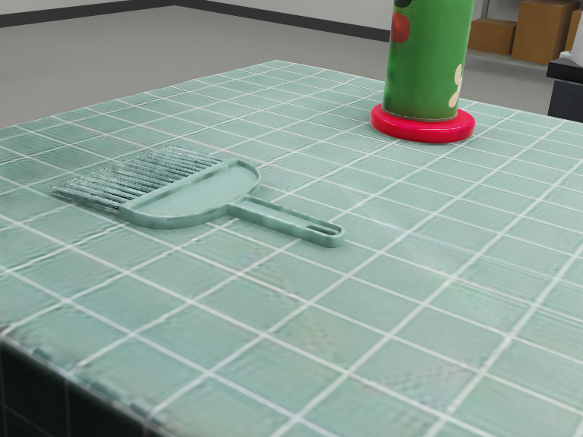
What's the depth of the light green utensil @ (201, 180) in this frame? Around 514 millimetres
What's the depth of the surface at (128, 366) in this frame? Around 324 millimetres
What's the depth of the green chips can @ (437, 62) in this frame? Around 625 millimetres
What's the depth of the red round disc @ (432, 130) in this frame? Around 634 millimetres
What's the depth of the surface at (417, 282) in this frame? Around 409 millimetres
What's the depth of the surface at (335, 298) in this frame? Around 388 millimetres
